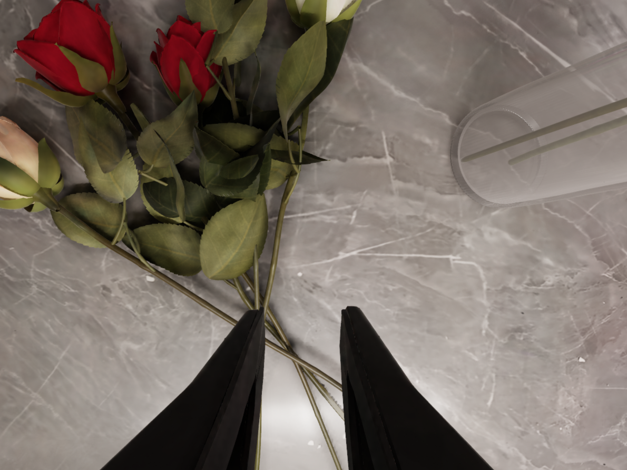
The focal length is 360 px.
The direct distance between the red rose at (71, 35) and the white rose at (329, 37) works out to 157 mm.
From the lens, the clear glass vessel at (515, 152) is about 224 mm away.
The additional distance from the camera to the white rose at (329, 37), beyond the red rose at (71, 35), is 37 mm.
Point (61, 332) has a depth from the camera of 251 mm.
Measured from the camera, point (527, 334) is 308 mm away.
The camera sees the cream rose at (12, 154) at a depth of 211 mm.
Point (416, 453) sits 50 mm from the camera.
